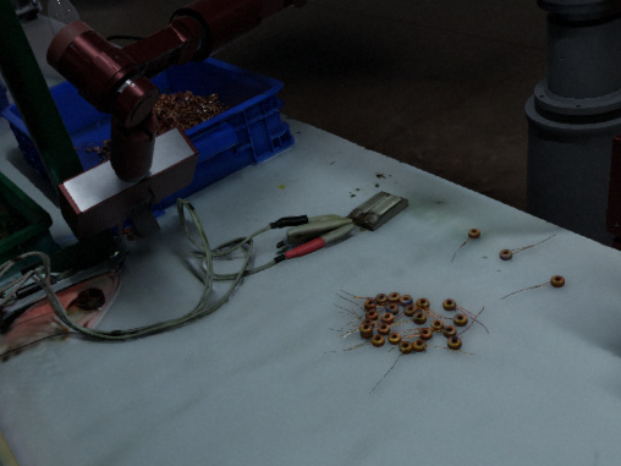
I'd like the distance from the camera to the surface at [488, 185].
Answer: about 226.9 centimetres
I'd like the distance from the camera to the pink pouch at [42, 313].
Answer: about 83.0 centimetres
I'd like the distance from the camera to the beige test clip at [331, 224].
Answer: about 85.6 centimetres
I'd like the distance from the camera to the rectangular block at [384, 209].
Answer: about 87.4 centimetres
